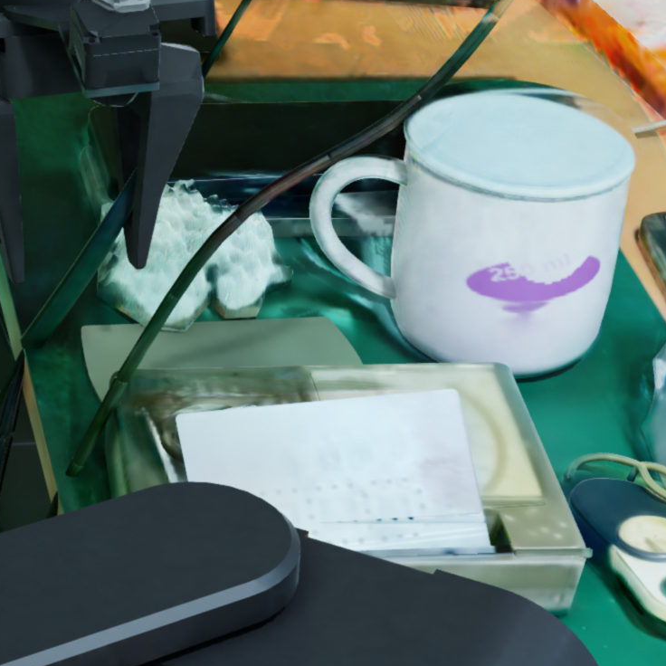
Question: What's the camera's distance to the folding magnifier at pixel (651, 540) in centimeters?
Answer: 97.3 cm.

Question: Depth to point (137, 131), please. Give it in centimeters.
Answer: 104.3 cm.

Question: What's the camera's distance to point (470, 336) in centimeters?
Answer: 106.9 cm.

Question: Work out how far point (492, 384) is from the camera's viewpoint. Give it in centimeters.
Answer: 102.2 cm.

